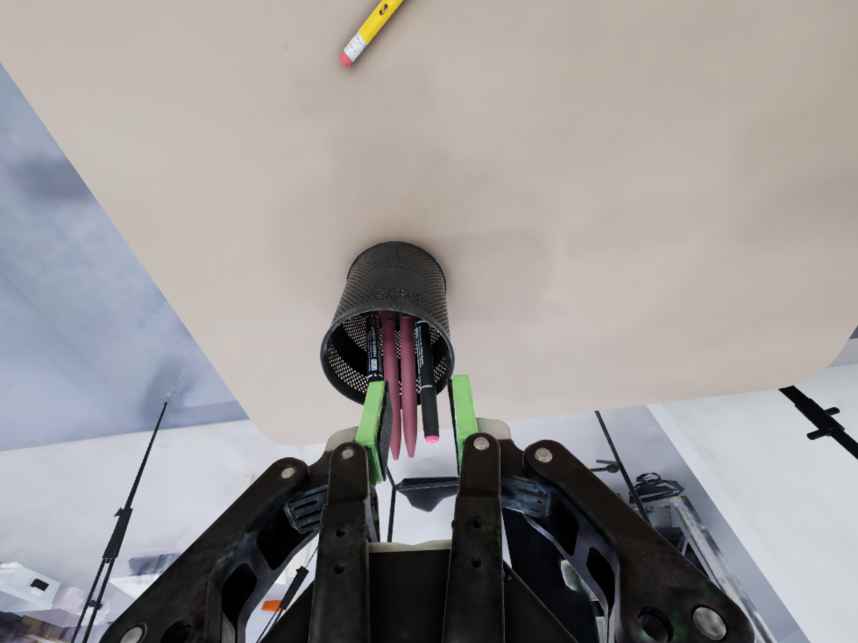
The along-axis distance from the fingertips to the black marker @ x=429, y=433 works out to 2.7 cm.
Getting the TCP in line with the black marker @ x=429, y=433 takes 0.5 cm to the right and 4.9 cm down.
From the current fingertip position, the dusky pink pen @ x=412, y=437 is reached by moving 0.5 cm to the left, 5.8 cm down and 3.2 cm forward.
For the fingers to line up with the point at x=181, y=155, the hand should shift 16.3 cm to the left.
The forward distance from the fingertips along the gripper's axis to the point at x=181, y=155 is 13.5 cm.
